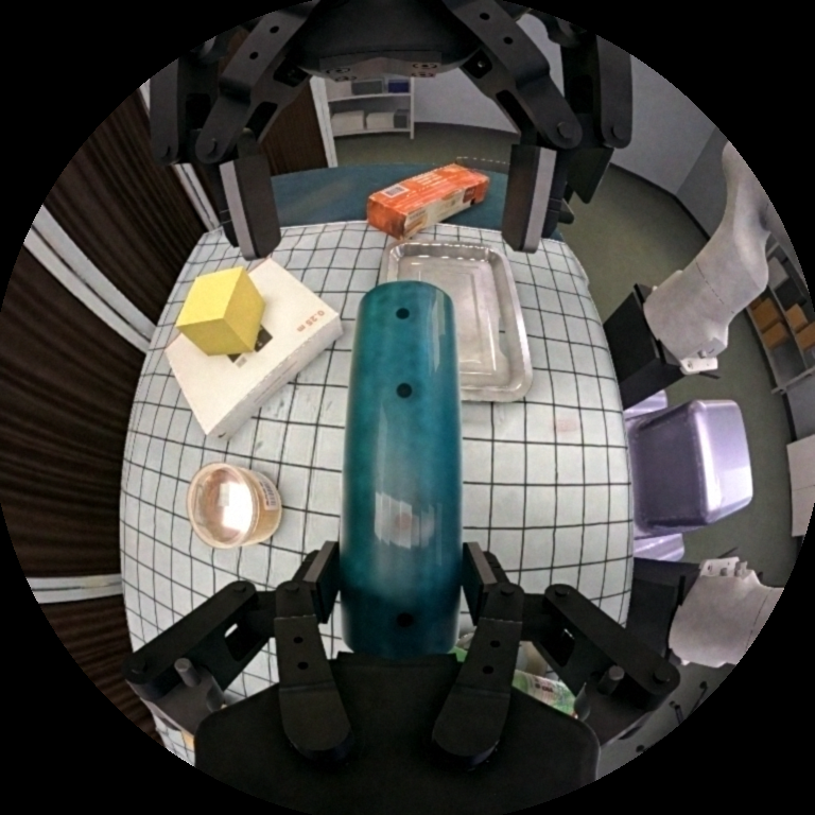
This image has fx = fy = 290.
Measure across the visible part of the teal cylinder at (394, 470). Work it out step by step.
Physical size ≈ 4.9 cm
Endpoints: (341, 470), (462, 470)
Size in the image = 462 − 341 = 121 px
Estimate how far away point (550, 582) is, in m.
0.243
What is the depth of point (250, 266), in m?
0.390
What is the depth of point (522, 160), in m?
0.061
